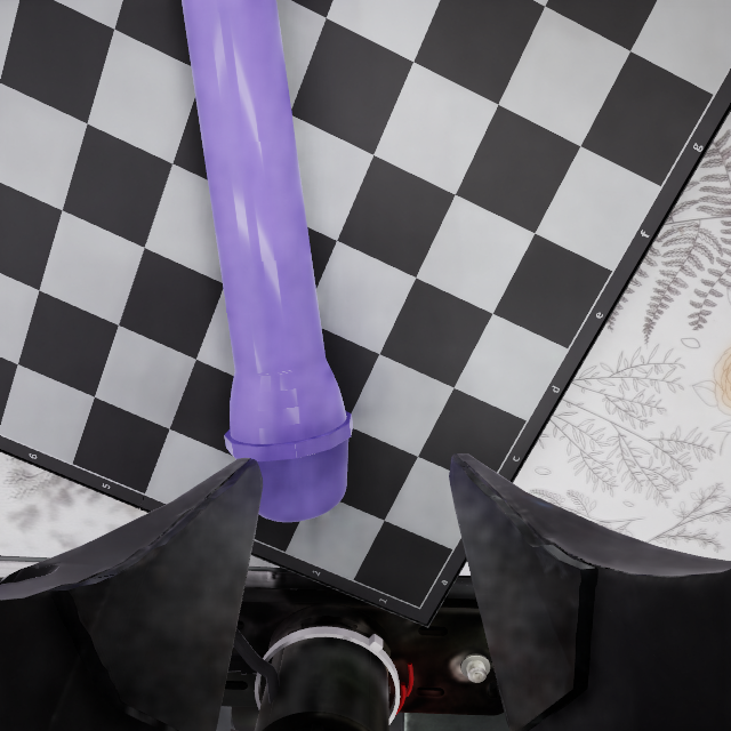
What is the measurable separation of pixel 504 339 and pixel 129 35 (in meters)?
0.189

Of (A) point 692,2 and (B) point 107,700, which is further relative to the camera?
(A) point 692,2

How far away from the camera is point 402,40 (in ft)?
0.609

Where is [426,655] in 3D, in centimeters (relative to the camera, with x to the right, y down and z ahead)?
(3.3, 15.8, 27.1)

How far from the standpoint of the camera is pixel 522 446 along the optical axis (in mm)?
223

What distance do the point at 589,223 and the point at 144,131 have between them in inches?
7.12

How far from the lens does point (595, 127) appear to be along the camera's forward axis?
0.626 ft

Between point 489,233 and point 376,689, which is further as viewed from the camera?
point 376,689

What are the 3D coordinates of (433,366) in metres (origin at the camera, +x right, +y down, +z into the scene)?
(0.029, 0.000, 0.215)

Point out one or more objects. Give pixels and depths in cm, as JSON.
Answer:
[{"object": "purple cylinder", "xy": [274, 339], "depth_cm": 17.4}]

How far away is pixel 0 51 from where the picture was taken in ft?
0.625

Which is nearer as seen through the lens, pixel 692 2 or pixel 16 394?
pixel 692 2

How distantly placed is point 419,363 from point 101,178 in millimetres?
151

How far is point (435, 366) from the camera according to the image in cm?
21.5

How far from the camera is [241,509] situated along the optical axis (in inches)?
4.91

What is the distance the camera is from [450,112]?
191 millimetres

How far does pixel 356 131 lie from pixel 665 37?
0.388ft

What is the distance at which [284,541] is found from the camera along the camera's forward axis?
23.8 centimetres
